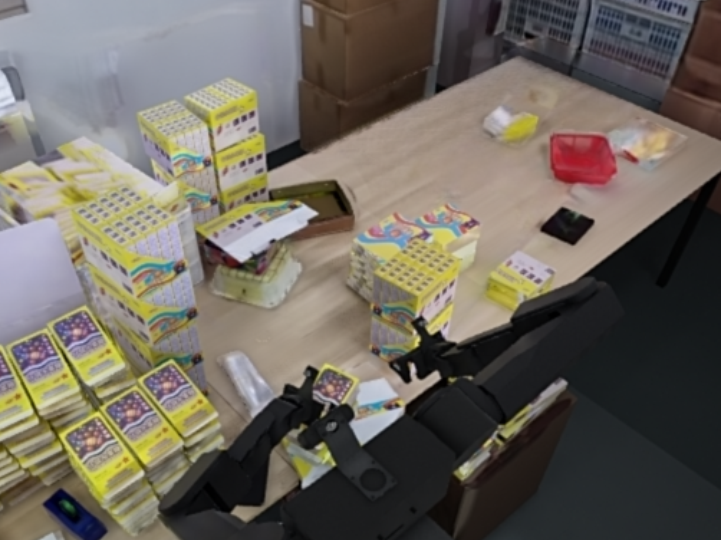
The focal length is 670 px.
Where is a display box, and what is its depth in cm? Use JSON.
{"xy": [145, 262], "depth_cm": 149.1}
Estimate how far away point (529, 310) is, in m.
1.272
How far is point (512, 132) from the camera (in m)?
2.802
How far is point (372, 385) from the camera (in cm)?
190.4
